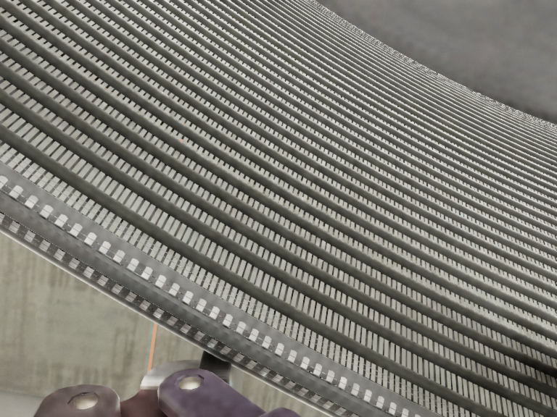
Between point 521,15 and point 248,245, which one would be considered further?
point 521,15

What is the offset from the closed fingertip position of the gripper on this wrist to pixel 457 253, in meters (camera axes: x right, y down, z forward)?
(0.022, -0.018, 0.009)

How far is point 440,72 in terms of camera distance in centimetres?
55.2

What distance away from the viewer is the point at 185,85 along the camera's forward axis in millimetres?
166

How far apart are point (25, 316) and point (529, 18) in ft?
3.417

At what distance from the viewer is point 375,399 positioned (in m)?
0.124

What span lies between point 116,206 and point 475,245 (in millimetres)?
124

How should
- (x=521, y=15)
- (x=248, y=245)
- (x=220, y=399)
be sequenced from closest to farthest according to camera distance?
1. (x=220, y=399)
2. (x=248, y=245)
3. (x=521, y=15)

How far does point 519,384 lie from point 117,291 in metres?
0.106

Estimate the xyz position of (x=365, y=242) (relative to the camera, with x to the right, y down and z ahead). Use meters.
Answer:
(0.025, 0.010, 0.160)

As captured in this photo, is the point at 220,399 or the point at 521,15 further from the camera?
the point at 521,15

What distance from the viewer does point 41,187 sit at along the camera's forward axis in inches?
4.40

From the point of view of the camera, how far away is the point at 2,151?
111mm

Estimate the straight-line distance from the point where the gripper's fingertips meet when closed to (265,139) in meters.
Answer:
0.066

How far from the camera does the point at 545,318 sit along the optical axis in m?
0.173

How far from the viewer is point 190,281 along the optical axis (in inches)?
4.64

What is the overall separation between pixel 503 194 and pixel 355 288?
0.109 m

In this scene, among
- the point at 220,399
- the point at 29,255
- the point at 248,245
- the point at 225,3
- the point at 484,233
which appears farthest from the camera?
the point at 29,255

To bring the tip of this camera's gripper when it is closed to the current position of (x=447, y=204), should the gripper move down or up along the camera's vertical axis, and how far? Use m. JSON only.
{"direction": "up", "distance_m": 0.034}

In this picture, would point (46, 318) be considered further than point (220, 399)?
Yes

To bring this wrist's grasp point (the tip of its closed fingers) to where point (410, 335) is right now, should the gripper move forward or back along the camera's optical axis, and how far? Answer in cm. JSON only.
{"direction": "back", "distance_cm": 2.4}

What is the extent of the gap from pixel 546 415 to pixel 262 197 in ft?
0.300

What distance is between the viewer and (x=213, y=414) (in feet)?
0.320

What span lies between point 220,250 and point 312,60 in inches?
4.97

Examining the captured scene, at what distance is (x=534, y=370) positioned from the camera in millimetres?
154

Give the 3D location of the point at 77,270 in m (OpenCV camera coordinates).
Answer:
(-0.040, 0.012, 0.114)

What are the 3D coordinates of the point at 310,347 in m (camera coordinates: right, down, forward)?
(0.007, 0.031, 0.124)
